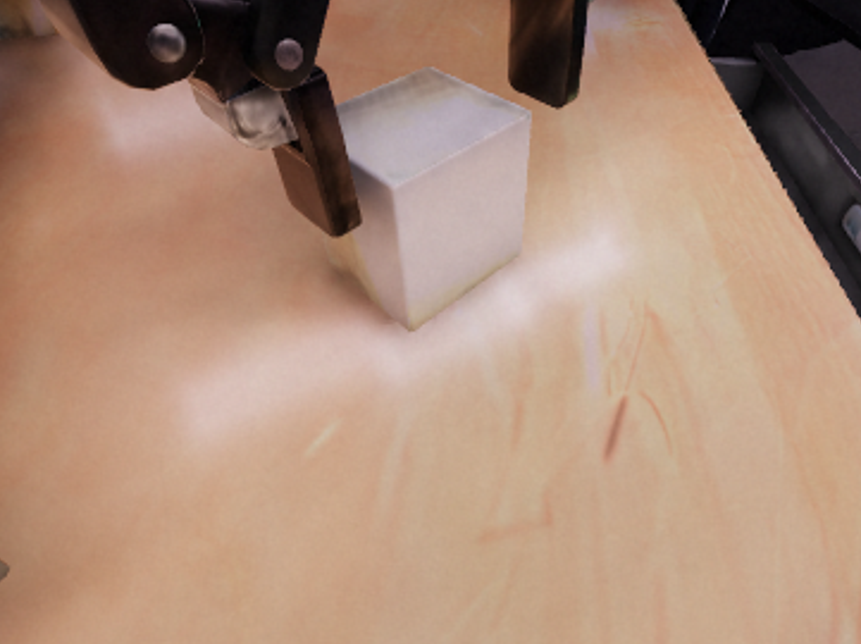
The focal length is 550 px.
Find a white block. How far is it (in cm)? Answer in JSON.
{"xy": [454, 163], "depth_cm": 12.7}
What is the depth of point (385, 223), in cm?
12.7
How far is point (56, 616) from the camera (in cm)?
10.4
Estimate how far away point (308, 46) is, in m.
0.093
